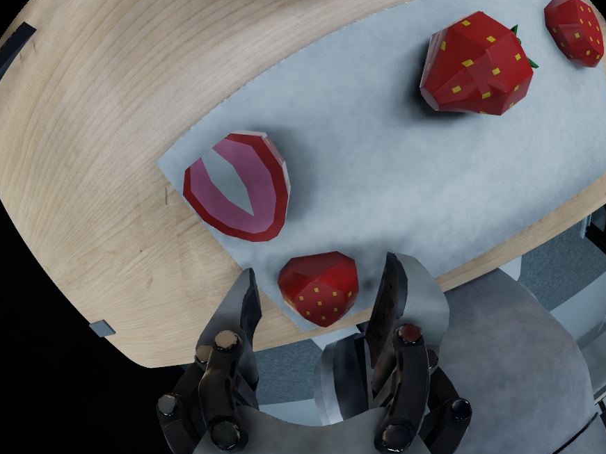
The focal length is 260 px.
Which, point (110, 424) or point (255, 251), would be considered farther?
point (110, 424)

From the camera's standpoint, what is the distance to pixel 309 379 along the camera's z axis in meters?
1.333

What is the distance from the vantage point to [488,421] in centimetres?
8.5

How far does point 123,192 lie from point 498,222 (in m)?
0.216

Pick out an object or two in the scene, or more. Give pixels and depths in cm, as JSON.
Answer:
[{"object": "whole strawberry", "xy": [476, 53], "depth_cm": 5.1}]

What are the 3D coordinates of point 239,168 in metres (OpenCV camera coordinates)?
(-0.023, -0.021, 0.089)

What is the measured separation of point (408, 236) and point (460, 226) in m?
0.030

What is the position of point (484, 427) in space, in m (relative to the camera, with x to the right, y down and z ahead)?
(0.101, 0.110, 0.084)

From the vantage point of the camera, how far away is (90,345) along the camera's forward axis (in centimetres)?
80.5

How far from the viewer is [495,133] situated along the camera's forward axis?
91mm

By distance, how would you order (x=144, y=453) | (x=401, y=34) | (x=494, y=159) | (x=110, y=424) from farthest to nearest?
(x=144, y=453)
(x=110, y=424)
(x=494, y=159)
(x=401, y=34)

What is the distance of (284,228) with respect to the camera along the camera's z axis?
122 mm

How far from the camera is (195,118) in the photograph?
0.106 meters

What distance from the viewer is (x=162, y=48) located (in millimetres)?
88

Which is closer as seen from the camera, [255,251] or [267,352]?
[255,251]

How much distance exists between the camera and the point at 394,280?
0.087m

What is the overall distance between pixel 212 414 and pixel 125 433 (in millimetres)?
1384

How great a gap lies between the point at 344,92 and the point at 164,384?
160.0 cm
